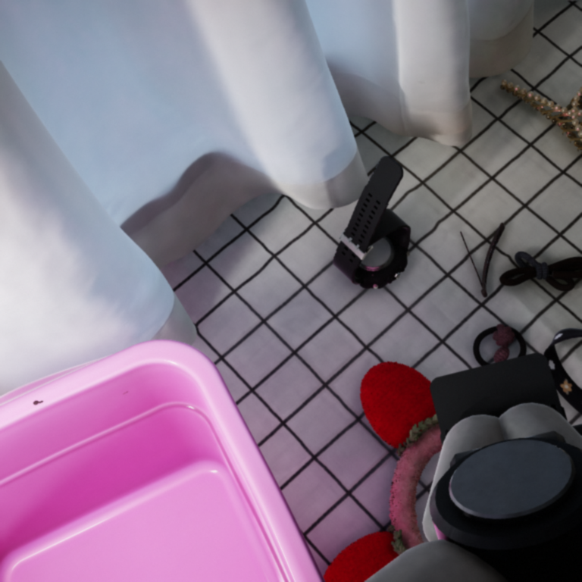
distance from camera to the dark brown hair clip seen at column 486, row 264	0.853 m
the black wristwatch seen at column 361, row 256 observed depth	0.815 m
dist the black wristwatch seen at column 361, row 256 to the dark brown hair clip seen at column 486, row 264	0.114 m
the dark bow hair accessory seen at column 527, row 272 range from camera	0.844 m
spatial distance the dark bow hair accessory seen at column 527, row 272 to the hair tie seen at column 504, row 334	0.063 m
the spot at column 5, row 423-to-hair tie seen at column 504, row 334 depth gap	0.164 m
